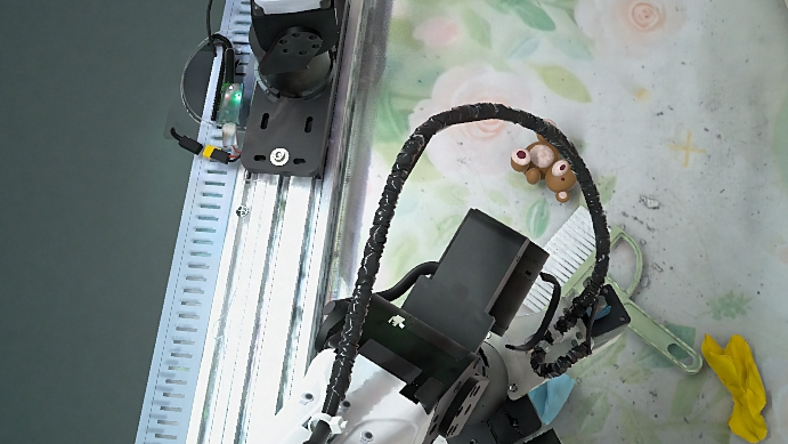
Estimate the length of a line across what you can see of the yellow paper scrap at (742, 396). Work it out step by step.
Physical size ≈ 7.3 cm
Opposite edges: (725, 347), (758, 441)
Apparent size = √((758 − 725)² + (441 − 347)²) = 100 px
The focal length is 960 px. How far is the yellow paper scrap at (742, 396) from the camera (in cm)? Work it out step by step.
Distance from the camera = focal length × physical size ÷ apparent size = 960 × 7.3 ÷ 100 = 70.1 cm
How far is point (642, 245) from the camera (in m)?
0.800
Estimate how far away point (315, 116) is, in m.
0.846
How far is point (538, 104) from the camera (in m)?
0.859
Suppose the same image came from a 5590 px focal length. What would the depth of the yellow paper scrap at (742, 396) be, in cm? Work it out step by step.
Distance from the camera = focal length × physical size ÷ apparent size = 5590 × 7.3 ÷ 100 = 408.1 cm
